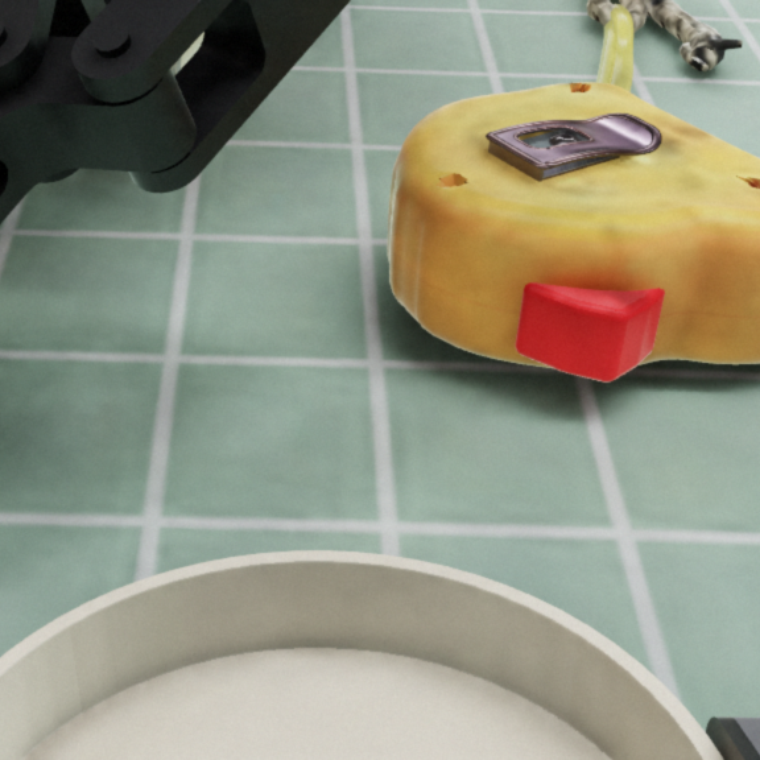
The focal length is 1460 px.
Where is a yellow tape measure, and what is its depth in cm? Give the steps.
Pixel: (652, 221)
Edge pixels: (450, 343), (737, 147)
Apparent size = √((737 - 450)² + (343 - 147)²) = 348 px
Actual size ≈ 6.6 cm
Depth = focal length × actual size / apparent size = 1460 × 6.6 / 348 = 27.7 cm
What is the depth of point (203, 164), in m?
0.210
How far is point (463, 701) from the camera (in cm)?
15.9
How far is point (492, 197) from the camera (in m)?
0.256
